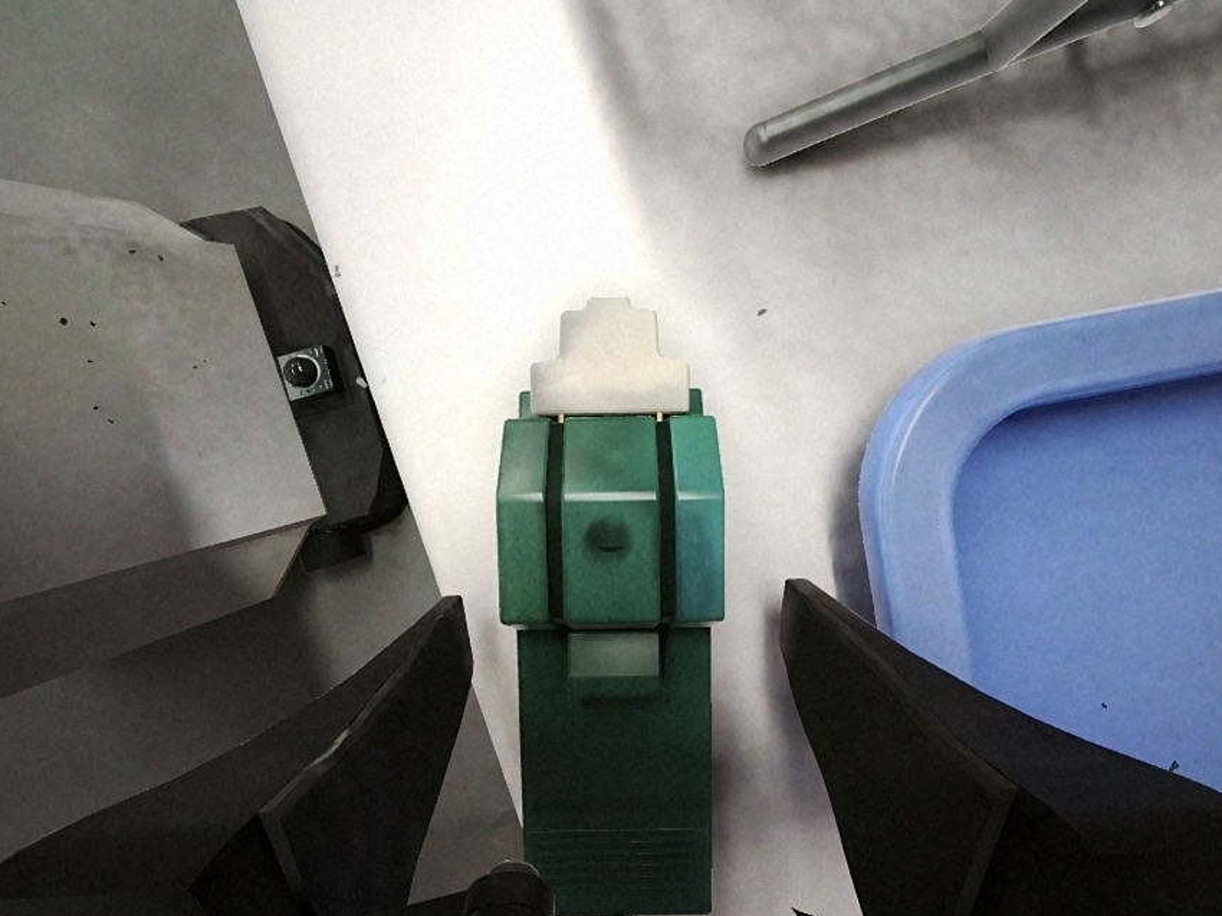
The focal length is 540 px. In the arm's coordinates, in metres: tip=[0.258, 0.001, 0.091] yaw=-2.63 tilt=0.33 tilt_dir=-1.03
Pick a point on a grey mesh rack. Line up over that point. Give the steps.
Grey mesh rack: at (933, 74)
Where the gripper would land: (626, 603)
Error right in the image ≈ 0.074 m
Error up in the image ≈ 0.122 m
Image right, in the arm's axes = (cos(yaw), sin(yaw)) = (cos(-2.63), sin(-2.63)) = (-0.872, -0.490)
Image up, in the arm's axes = (-sin(yaw), cos(yaw)) = (0.490, -0.872)
Move = error right · image right + error up · image up = 0.074 · (-0.872, -0.490) + 0.122 · (0.490, -0.872) = (-0.005, -0.143) m
New position = tip + move = (0.258, 0.001) + (-0.005, -0.143) = (0.253, -0.142) m
Length of the move = √((-0.005)² + (-0.143)²) = 0.143 m
Already lined up (within 0.02 m)? 0.143 ≥ 0.02, so no
